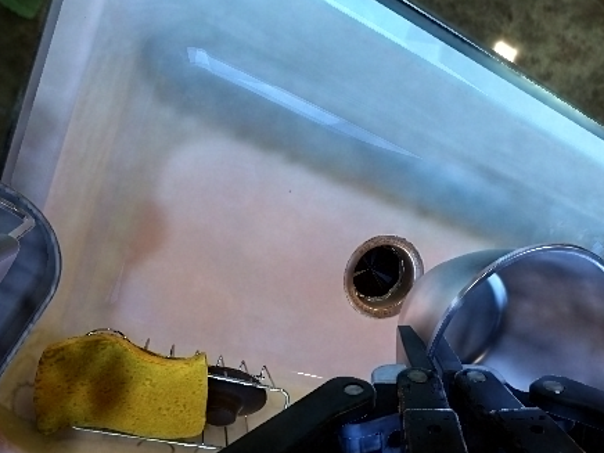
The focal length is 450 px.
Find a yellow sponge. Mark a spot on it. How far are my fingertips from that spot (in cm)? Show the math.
Where the fingertips would meet: at (415, 352), depth ~ 16.9 cm
Yellow sponge: at (69, 378), depth ~ 33.9 cm
Forward = object depth - fingertip depth = 33.9 - 16.9 = 17.0 cm
Right of the fingertips ~ -23.7 cm
Down from the fingertips ~ 5.1 cm
Distance = sqrt(forward**2 + right**2 + down**2) = sqrt(17.0**2 + (-23.7)**2 + 5.1**2) = 29.6 cm
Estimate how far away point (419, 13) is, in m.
0.307
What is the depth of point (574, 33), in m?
0.348
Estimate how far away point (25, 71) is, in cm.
24.1
